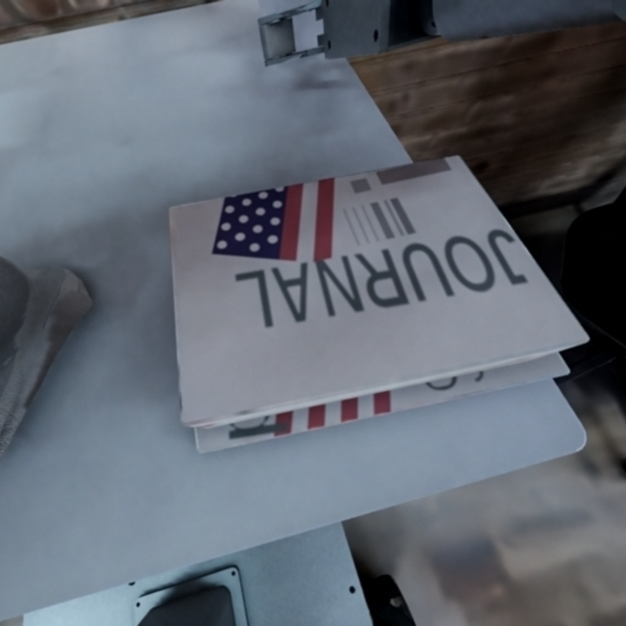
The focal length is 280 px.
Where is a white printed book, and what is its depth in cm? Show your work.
Location: (473, 295)
Edge pixels: (175, 320), (527, 250)
Size in pixels = √((527 − 175)² + (320 − 250)²) = 359 px
Real size ≈ 16.9 cm
Depth = focal length × real size ÷ size in pixels = 280 × 16.9 ÷ 359 = 13.2 cm
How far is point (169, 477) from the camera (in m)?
0.166
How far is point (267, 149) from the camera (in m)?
0.272
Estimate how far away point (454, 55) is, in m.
0.546
